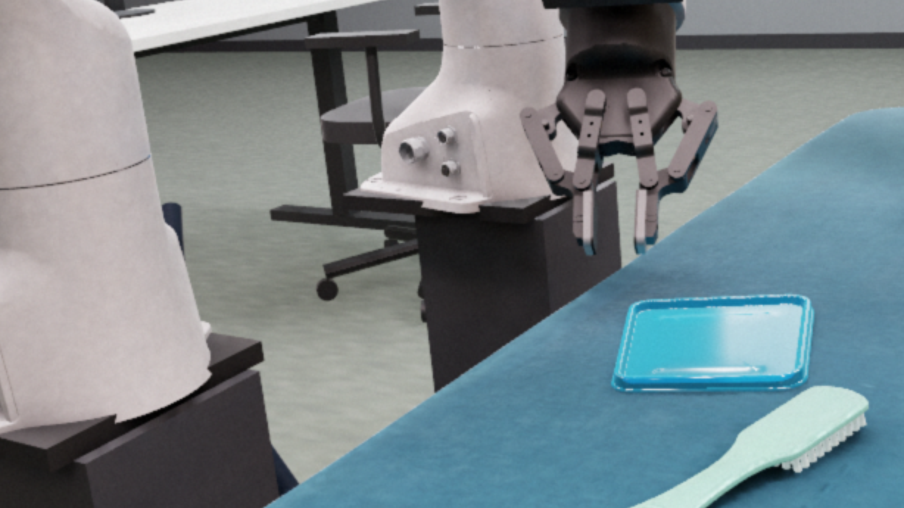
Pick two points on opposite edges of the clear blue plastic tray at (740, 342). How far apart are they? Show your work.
Real size: about 11.3 cm
Edge pixels: (620, 344), (811, 342)
Apparent size = sqrt((811 - 620)^2 + (344 - 342)^2) = 191 px
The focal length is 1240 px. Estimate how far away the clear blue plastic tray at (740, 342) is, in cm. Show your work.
Depth = focal length * real size / apparent size = 1240 * 11.3 / 191 = 73.4 cm
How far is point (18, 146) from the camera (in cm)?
67.4
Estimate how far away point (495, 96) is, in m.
1.089
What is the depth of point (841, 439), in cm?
61.7
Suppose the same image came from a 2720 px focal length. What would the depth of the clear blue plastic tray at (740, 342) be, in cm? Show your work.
Depth = focal length * real size / apparent size = 2720 * 11.3 / 191 = 160.9 cm
